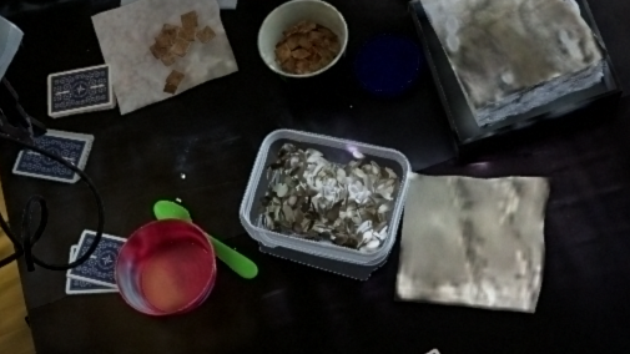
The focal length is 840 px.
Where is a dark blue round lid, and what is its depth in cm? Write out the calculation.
Location: (383, 55)
Opposite edges: (354, 65), (422, 65)
Span in pixels = 422 - 354 = 68 px
Actual span ≈ 9.1 cm
Distance from the camera = focal length × actual span / span in pixels = 840 × 9.1 / 68 = 112.4 cm
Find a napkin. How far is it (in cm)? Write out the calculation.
Location: (477, 261)
Opposite edges: (401, 234), (543, 245)
Span in pixels = √((543 - 401)² + (245 - 234)²) = 142 px
Actual span ≈ 17.3 cm
Distance from the camera = focal length × actual span / span in pixels = 840 × 17.3 / 142 = 102.3 cm
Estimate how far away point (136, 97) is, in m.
1.117
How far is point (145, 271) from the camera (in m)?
1.039
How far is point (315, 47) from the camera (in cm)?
109.7
